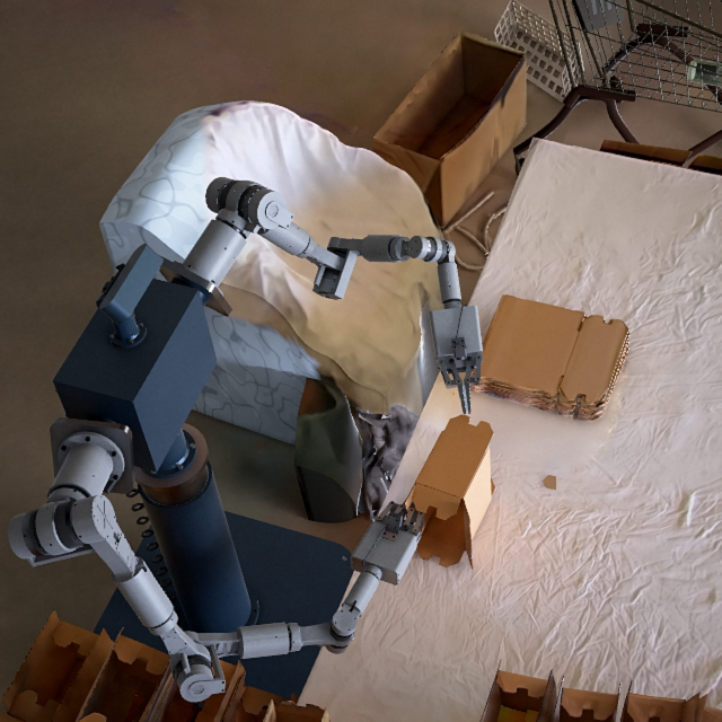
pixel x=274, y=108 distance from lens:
3.7 meters
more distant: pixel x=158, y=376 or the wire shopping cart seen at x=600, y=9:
The wire shopping cart seen at x=600, y=9
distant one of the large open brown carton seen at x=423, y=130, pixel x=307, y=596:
The large open brown carton seen at x=423, y=130
